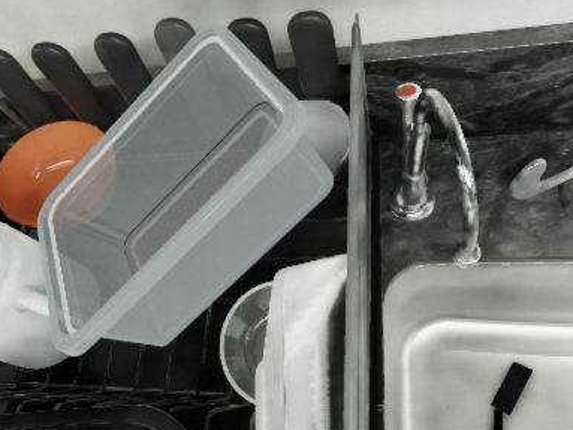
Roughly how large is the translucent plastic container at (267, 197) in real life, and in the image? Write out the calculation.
Real span ≈ 17.9 cm
Edges: (49, 318), (287, 90)
Span in the image = sqrt((287 - 49)^2 + (318 - 90)^2) = 330 px
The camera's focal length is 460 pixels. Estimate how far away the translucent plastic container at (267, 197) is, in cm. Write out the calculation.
Distance = focal length * real span / span in the image = 460 * 17.9 / 330 = 25.0 cm
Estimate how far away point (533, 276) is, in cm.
38.9
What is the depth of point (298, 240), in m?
0.39
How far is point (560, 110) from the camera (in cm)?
37.5
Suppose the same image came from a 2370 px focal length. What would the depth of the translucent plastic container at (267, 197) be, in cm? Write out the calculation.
Distance = focal length * real span / span in the image = 2370 * 17.9 / 330 = 128.6 cm
